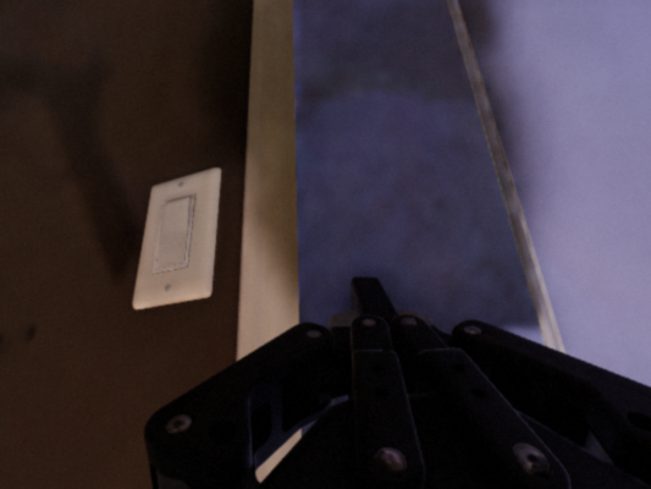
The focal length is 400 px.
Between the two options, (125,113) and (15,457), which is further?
(125,113)

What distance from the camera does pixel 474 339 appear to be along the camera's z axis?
119 mm

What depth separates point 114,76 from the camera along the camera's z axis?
47.7cm

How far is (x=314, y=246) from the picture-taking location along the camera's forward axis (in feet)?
0.648

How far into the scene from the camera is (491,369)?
129mm

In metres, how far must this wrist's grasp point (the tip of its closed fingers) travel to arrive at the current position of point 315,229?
0.047

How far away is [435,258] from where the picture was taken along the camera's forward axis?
182mm

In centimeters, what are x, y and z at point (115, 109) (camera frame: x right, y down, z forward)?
(-24.1, -15.5, 44.6)

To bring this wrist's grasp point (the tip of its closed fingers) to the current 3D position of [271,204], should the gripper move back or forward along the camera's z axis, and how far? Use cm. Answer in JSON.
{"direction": "forward", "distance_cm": 12.8}

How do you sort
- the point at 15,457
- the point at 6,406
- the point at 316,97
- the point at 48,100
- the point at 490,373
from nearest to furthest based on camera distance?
the point at 490,373
the point at 316,97
the point at 15,457
the point at 6,406
the point at 48,100

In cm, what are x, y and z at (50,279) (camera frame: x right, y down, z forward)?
(-26.2, 3.3, 36.9)

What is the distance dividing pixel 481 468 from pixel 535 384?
0.041m

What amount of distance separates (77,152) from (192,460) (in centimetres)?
46.6

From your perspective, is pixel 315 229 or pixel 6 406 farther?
pixel 6 406

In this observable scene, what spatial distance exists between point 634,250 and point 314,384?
154 mm

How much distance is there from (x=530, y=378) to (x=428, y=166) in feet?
0.389

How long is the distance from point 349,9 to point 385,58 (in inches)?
2.18

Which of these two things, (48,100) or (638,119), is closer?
(638,119)

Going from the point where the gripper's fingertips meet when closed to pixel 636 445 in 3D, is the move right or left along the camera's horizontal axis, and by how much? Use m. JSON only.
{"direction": "right", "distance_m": 0.047}

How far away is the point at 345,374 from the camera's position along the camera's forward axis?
0.400 feet

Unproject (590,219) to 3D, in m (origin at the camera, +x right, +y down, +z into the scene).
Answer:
(0.120, -0.011, 0.188)

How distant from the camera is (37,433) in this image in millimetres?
302

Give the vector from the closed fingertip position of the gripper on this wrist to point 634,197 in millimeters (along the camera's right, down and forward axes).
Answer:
(123, -44, 14)

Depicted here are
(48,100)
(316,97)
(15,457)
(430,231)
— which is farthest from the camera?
(48,100)

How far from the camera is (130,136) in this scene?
41.6 cm

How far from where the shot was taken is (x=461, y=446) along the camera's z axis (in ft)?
0.274

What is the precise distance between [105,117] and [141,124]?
65 millimetres
